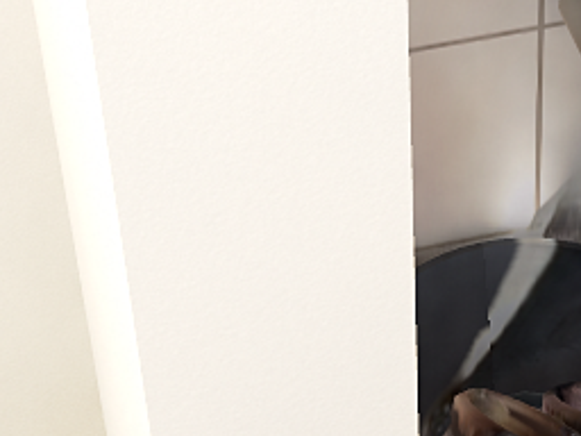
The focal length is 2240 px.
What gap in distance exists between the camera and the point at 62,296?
2.156 metres

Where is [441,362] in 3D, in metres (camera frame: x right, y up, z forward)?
(0.149, -0.142, 2.211)

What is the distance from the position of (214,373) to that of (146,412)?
4.7 centimetres

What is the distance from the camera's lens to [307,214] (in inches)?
44.14

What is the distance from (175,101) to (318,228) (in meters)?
0.118

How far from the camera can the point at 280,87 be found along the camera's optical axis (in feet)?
3.484

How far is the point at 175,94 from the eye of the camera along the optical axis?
1.051 metres

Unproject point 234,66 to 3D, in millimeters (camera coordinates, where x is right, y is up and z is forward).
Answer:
(-26, 71, 1048)

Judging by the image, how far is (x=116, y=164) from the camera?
3.517ft

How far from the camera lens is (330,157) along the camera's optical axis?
1.099m

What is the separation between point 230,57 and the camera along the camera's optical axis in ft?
3.424

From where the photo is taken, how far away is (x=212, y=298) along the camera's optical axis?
3.760 ft

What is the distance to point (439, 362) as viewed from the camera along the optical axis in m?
2.209

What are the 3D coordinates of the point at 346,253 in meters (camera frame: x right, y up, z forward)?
(0.028, -0.018, 1.145)
